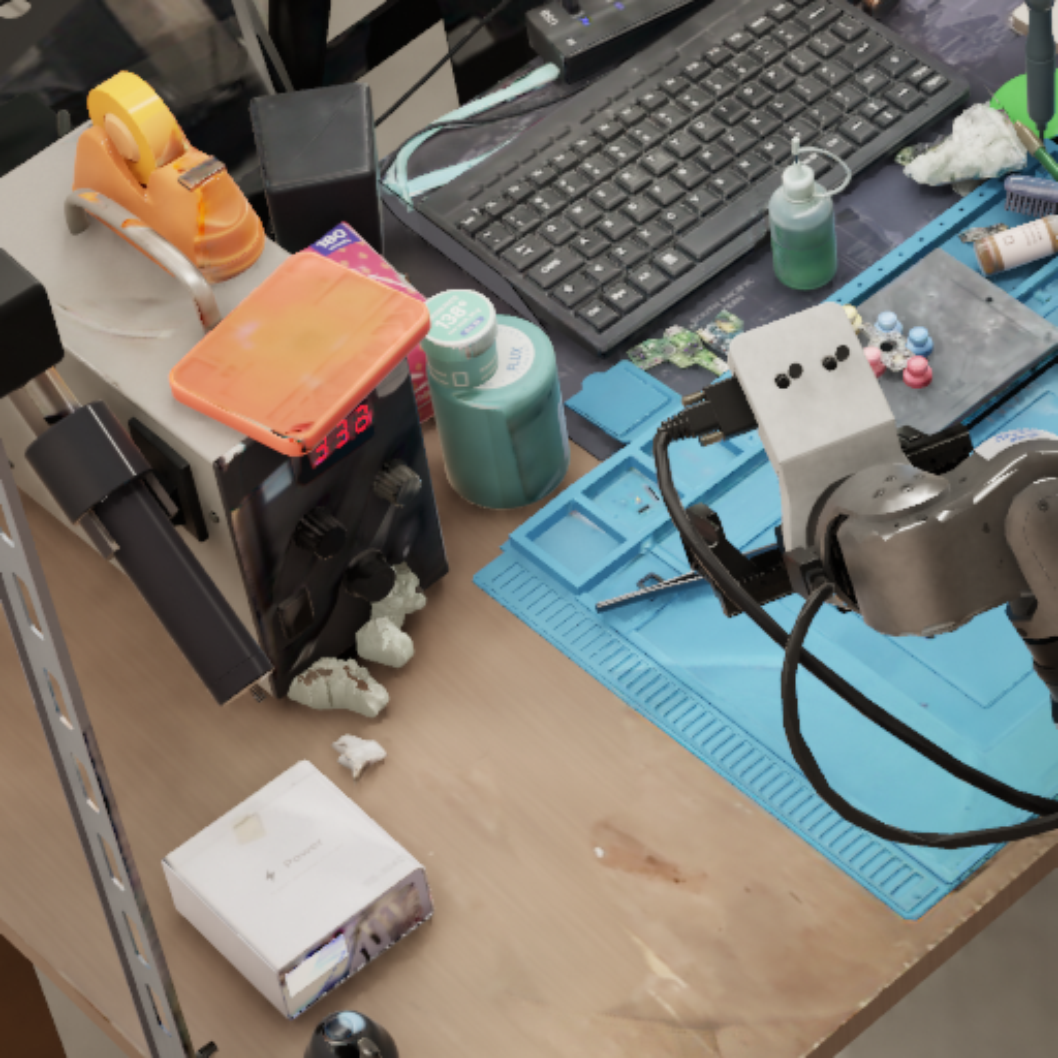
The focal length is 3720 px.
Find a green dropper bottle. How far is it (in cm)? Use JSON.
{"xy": [808, 249], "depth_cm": 187.2}
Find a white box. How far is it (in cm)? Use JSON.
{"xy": [296, 904], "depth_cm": 162.5}
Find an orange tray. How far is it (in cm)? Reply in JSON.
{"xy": [298, 375], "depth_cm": 164.4}
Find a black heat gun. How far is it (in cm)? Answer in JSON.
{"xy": [230, 668], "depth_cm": 163.5}
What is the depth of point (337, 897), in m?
1.624
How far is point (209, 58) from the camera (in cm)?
254.5
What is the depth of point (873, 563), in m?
1.373
